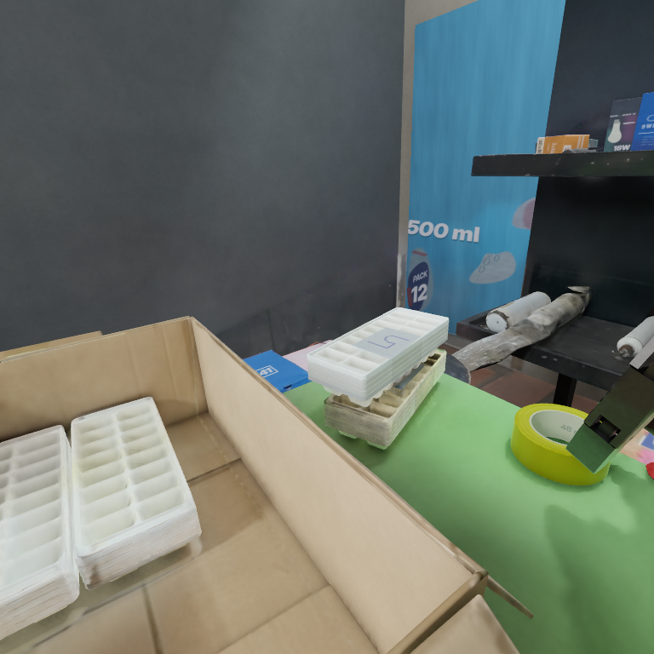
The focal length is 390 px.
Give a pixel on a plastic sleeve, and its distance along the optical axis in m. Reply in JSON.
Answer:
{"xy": [525, 331], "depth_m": 0.946}

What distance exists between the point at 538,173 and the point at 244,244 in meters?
1.375

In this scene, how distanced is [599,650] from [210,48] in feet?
6.550

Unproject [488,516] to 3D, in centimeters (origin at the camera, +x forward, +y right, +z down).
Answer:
(42.9, 17.8, 20.9)

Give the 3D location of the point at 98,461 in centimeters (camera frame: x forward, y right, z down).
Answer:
(45.0, -26.5, 15.5)

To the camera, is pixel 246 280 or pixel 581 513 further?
pixel 246 280

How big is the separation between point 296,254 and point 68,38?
1.207 meters

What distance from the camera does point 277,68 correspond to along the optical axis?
1762 mm

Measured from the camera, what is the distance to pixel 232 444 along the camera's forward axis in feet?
1.797

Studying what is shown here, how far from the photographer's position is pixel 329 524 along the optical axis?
32.9cm

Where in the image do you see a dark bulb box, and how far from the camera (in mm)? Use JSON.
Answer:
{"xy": [620, 141], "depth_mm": 936}

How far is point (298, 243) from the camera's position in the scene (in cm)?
208.8

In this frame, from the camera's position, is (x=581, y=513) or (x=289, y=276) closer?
(x=581, y=513)

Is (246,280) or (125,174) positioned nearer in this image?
(125,174)

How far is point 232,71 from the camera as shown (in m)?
1.649

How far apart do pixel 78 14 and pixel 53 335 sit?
1121mm

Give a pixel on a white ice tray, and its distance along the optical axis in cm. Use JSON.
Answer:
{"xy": [357, 359], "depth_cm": 52.7}

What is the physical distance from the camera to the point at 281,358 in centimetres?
155.7

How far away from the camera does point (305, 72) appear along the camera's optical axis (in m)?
1.850

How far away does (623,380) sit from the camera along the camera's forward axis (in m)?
0.349
